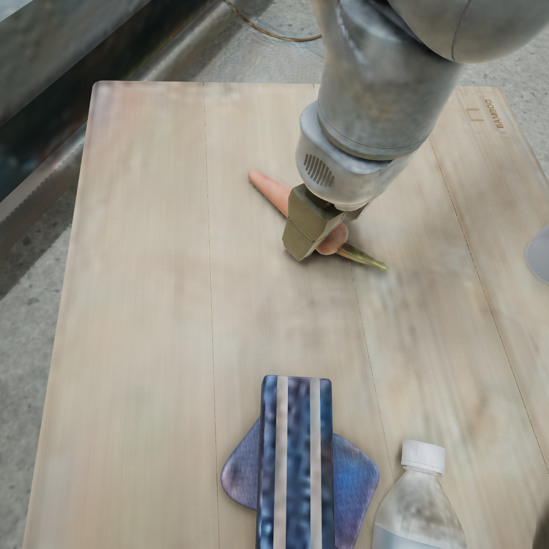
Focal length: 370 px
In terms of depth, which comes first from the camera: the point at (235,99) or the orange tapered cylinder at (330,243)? the orange tapered cylinder at (330,243)
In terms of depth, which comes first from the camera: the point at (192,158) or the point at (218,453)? the point at (218,453)
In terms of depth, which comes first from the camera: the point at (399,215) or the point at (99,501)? the point at (99,501)
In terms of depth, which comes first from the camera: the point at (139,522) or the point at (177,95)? the point at (139,522)
